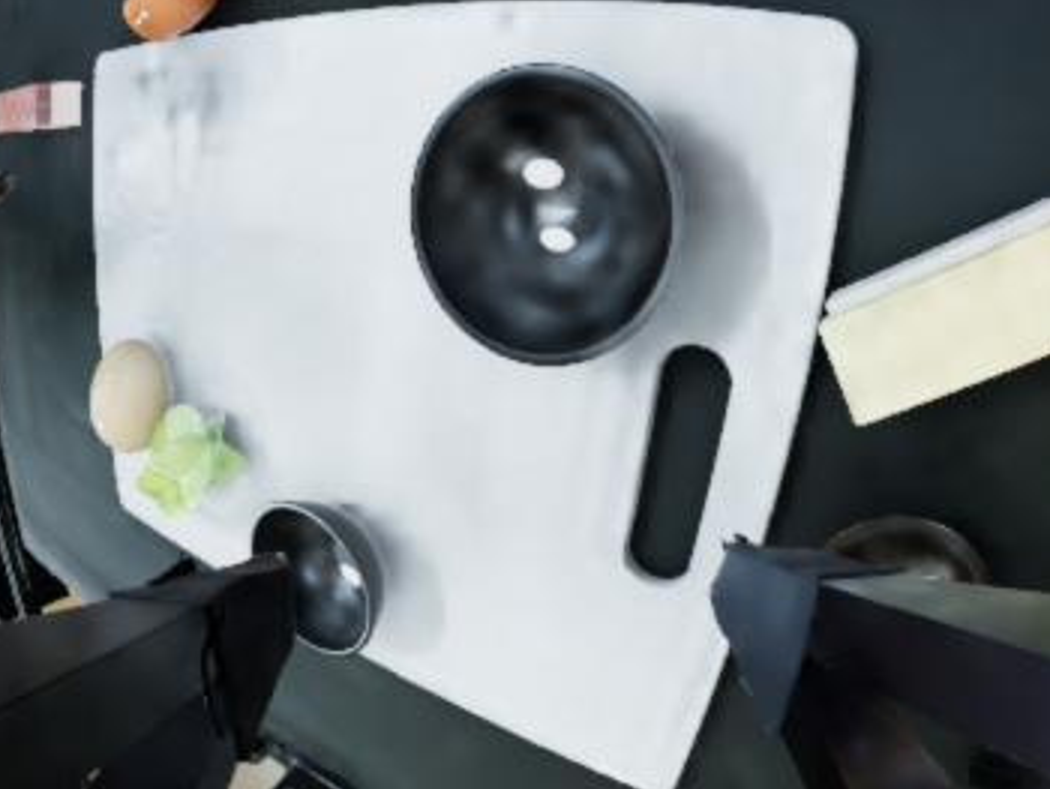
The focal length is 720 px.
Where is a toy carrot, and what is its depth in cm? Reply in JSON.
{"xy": [160, 4], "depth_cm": 24.9}
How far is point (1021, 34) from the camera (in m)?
0.127
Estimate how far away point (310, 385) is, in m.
0.288
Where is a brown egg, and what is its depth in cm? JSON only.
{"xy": [127, 409], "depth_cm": 31.4}
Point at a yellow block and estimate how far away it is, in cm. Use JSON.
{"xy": [994, 322], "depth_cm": 12.9}
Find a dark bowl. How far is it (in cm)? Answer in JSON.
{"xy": [496, 241], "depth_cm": 21.5}
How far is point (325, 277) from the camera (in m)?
0.267
